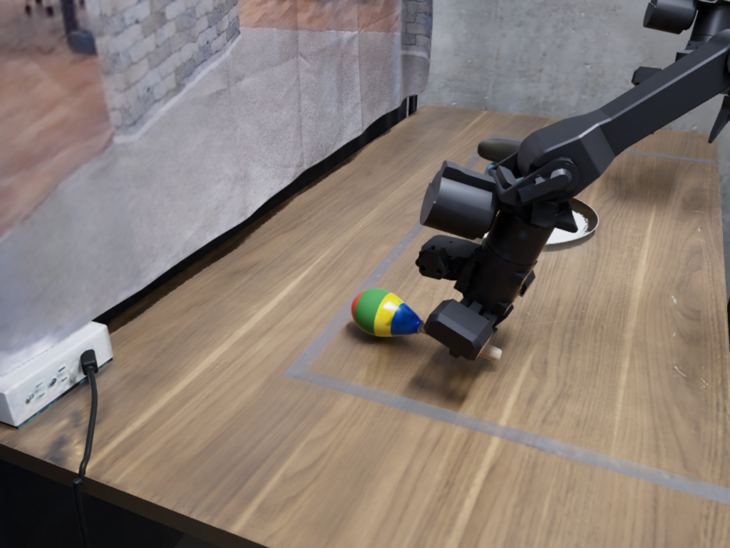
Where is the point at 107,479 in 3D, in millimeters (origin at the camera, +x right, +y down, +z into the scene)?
(-239, 190, 640)

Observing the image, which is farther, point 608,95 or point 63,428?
point 608,95

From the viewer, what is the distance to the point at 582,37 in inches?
66.41

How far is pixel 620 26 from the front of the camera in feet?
5.39

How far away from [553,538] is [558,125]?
1.248 ft

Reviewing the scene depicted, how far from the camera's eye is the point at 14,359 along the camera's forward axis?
27.87 inches

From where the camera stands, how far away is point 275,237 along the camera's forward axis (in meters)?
1.12

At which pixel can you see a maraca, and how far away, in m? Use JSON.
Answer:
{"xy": [383, 319], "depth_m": 0.815}

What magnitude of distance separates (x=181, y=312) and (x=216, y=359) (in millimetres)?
126

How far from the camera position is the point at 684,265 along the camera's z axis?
1037 mm

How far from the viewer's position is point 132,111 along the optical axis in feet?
2.60

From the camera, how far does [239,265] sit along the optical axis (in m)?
1.03

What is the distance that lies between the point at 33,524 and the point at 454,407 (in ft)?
1.83

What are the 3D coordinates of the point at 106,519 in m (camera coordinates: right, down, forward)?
(-0.377, 0.357, 1.005)

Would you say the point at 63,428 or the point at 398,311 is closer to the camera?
the point at 63,428

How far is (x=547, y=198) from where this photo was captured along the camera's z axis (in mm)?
649

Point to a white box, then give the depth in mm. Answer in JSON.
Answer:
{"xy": [39, 382], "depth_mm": 713}

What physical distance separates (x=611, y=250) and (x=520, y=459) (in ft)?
1.73

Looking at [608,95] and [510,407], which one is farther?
[608,95]
